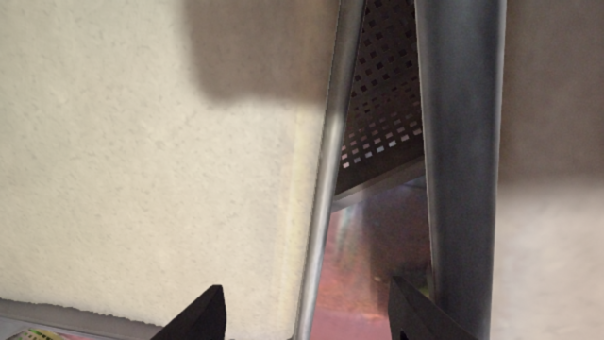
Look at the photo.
### Are my fingertips within 140 millimetres of the brown mesh basket at pixel (377,169)?
Options: No | Yes
No

### how to center the jaws on pixel (157,111)? left or right, up or down, how much
Options: 109 millimetres right; 5 millimetres up | 109 millimetres left; 5 millimetres up
109 millimetres left; 5 millimetres up

### What is the full left/right, up/down, forward/back move of the jaws toward pixel (119,59)?
Options: 127 millimetres left; 42 millimetres up; 172 millimetres forward | 127 millimetres right; 42 millimetres down; 172 millimetres forward | 127 millimetres right; 42 millimetres up; 172 millimetres forward | 127 millimetres left; 42 millimetres down; 172 millimetres forward
127 millimetres left; 42 millimetres up; 172 millimetres forward

### Distance from the jaw tips to pixel (157,111) along the approach axis?
Options: 174 millimetres | 96 millimetres | 53 millimetres | 29 millimetres
174 millimetres

### What distance lies between pixel (370,228) and the tips of the gripper?
Options: 1217 millimetres | 399 millimetres | 696 millimetres | 2127 millimetres
399 millimetres

